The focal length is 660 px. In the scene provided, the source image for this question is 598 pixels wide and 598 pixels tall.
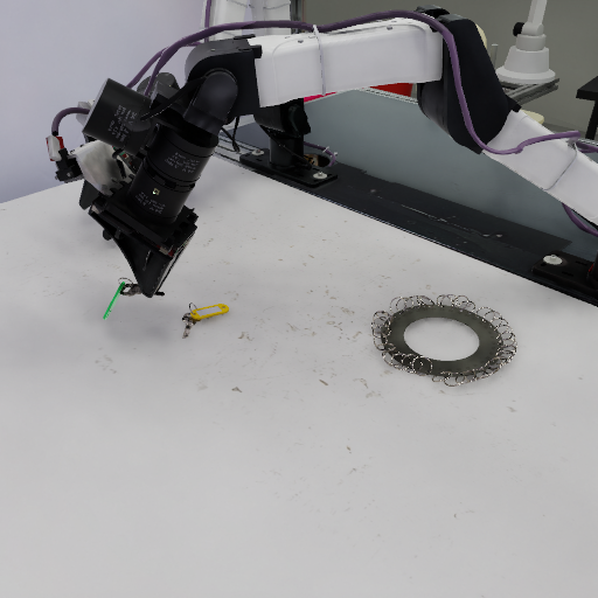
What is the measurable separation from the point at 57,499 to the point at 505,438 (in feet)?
1.363

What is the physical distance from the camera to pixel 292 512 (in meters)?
0.560

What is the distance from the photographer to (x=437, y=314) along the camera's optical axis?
2.632 feet

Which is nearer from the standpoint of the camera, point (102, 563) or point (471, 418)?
point (102, 563)

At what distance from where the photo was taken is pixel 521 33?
1607 millimetres

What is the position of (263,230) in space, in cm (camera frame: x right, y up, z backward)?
(-5.5, 10.5, -100.9)

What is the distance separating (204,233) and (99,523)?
1.766 ft

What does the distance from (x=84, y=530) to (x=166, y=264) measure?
0.904 ft

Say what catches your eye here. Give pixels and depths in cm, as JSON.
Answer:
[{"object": "keyring", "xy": [403, 353], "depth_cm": 73.9}, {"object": "key", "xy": [136, 287], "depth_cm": 76.7}]

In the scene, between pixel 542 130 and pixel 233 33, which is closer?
pixel 542 130

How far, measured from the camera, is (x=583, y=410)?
662mm

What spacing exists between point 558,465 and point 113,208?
496mm

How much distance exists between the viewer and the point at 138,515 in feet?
1.831

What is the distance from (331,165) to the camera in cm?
122.8

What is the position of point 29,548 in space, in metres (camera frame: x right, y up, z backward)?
(-0.219, -0.202, -0.532)

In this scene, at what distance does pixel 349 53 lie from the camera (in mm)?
611

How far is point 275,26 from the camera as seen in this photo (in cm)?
62.7

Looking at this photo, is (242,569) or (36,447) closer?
(242,569)
